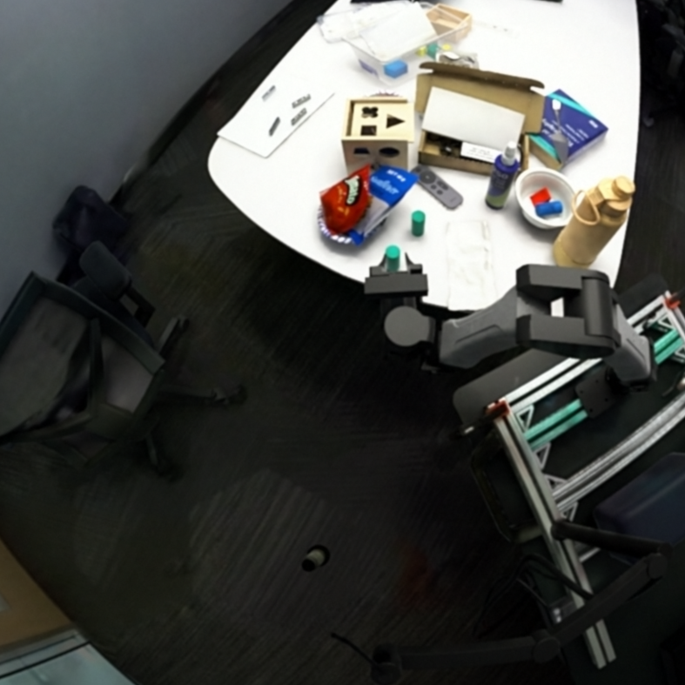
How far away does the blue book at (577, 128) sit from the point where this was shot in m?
0.824
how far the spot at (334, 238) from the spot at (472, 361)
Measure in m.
0.398
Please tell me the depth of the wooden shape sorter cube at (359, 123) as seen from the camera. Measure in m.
0.790
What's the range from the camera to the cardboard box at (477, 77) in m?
0.793
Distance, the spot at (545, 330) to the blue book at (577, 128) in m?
0.780
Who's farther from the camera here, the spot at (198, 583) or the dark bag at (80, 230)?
dark bag at (80, 230)
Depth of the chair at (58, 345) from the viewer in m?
0.805
